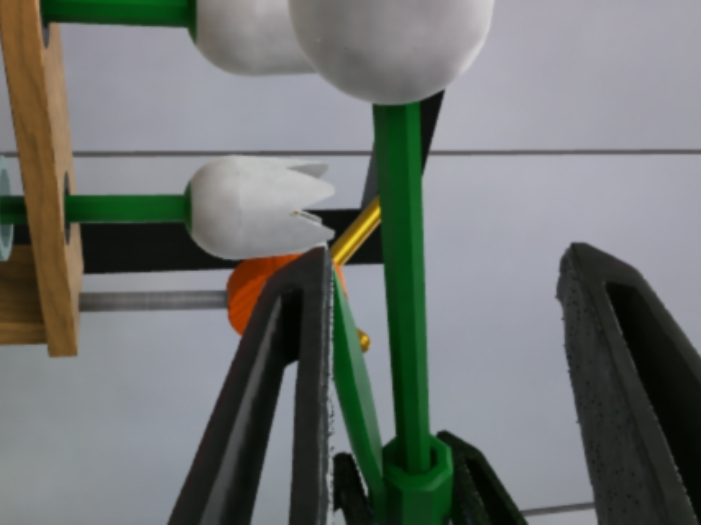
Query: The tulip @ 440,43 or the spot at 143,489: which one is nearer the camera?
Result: the tulip @ 440,43
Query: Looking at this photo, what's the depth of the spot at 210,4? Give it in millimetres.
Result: 197 millimetres
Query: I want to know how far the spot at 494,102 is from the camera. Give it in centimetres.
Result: 53.9 centimetres
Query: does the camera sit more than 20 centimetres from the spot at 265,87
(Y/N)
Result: Y
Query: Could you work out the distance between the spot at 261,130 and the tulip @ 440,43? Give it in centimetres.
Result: 41.1 centimetres
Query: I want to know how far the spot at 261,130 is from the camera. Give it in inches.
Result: 20.6 inches
